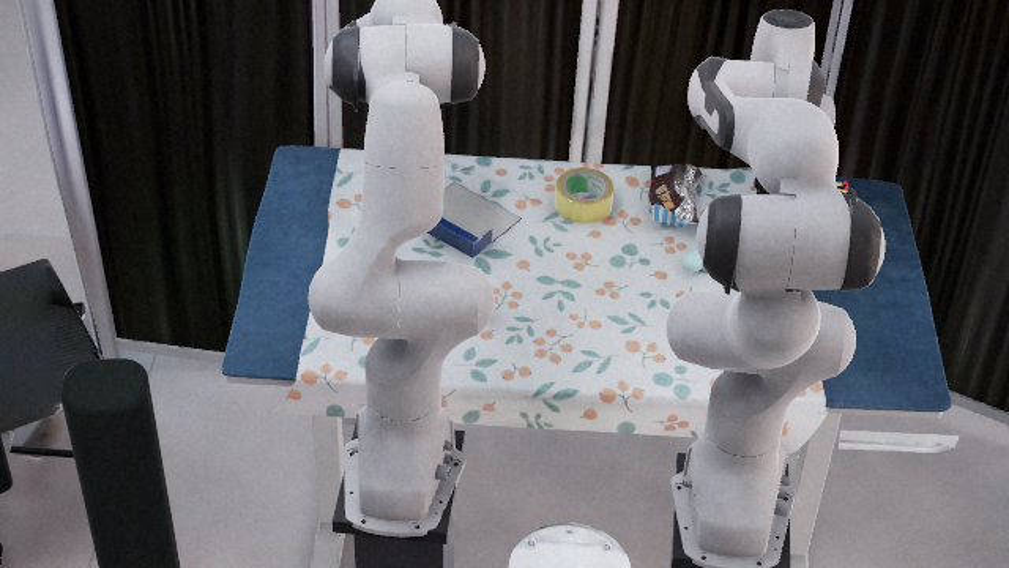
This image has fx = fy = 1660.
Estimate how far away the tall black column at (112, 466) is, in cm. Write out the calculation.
True size: about 14.8 cm
Opposite edges: (77, 473), (162, 458)
Apparent size = sqrt((162 - 77)^2 + (473 - 458)^2) = 86 px
Distance = focal length * true size / apparent size = 1660 * 14.8 / 86 = 285.7 cm
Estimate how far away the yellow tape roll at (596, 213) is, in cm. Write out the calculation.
True size: about 10.4 cm
Opposite edges: (554, 195), (613, 195)
Apparent size = 613 - 554 = 59 px
Distance = focal length * true size / apparent size = 1660 * 10.4 / 59 = 292.6 cm
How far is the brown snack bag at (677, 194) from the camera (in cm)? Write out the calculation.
True size: about 8.3 cm
Opposite edges: (649, 191), (695, 197)
Apparent size = sqrt((695 - 649)^2 + (197 - 191)^2) = 46 px
Distance = focal length * true size / apparent size = 1660 * 8.3 / 46 = 299.5 cm
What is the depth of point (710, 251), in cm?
194.6
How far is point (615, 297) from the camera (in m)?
2.84
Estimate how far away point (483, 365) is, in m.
2.71
